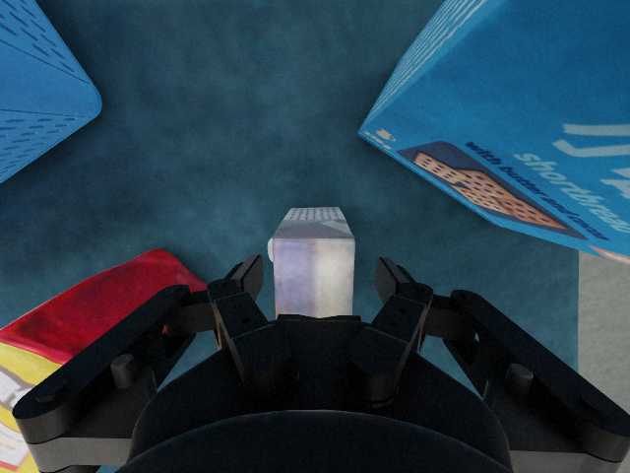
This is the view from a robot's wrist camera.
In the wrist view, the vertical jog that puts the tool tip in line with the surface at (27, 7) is 0.153 m up.
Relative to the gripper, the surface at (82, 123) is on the left.
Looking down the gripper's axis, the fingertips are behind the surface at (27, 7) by 0.020 m.
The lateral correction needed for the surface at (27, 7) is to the left.
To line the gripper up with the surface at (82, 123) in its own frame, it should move 0.167 m left and 0.094 m up.
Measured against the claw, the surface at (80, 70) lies left.
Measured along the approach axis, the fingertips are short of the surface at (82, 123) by 0.034 m.
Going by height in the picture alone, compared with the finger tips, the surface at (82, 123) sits higher.
